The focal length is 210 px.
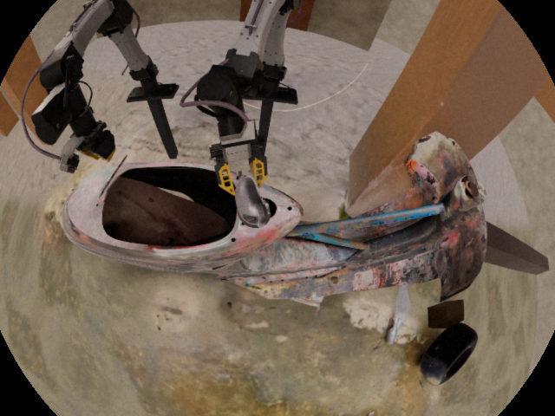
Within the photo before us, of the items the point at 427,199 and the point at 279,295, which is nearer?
the point at 427,199

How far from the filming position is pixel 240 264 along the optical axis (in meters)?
0.717

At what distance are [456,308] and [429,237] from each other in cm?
79.2

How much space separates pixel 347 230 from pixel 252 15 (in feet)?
3.008

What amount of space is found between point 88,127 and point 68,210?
298mm

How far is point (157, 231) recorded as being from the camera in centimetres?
59.8

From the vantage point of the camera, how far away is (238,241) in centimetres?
40.4

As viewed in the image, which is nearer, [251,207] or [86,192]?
[251,207]

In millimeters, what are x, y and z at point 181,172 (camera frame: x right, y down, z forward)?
(-275, -101, 551)

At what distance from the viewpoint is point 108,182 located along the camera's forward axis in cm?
42.7

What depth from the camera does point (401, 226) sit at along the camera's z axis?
751 millimetres

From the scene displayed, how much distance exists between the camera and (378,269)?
784 mm

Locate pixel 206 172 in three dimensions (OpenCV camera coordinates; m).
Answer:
(-0.190, -0.097, 0.535)

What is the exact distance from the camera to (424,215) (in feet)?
1.540

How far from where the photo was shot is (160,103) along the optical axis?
0.685 meters

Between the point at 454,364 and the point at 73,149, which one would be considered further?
the point at 454,364

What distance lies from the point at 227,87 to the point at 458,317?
1542 mm
